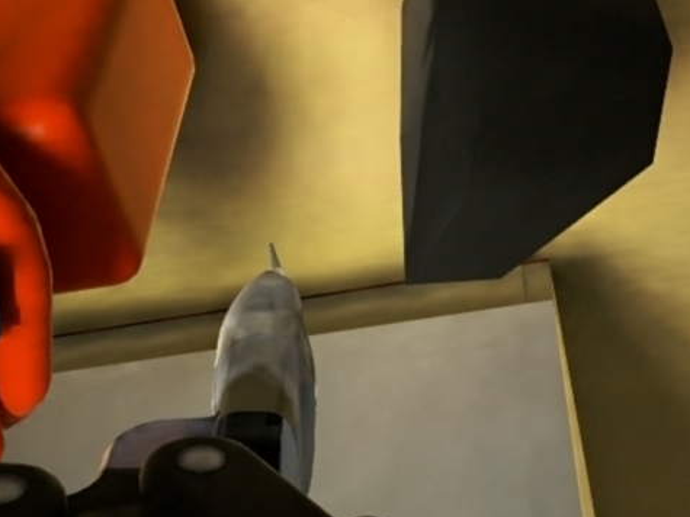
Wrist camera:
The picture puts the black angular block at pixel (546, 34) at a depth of 284 mm.
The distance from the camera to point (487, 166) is 265 mm.
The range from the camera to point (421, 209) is 267 mm.
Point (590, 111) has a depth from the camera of 277 mm.
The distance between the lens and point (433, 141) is 271 mm.
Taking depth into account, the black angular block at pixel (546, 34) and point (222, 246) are 179 mm apart.
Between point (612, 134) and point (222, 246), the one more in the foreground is point (612, 134).
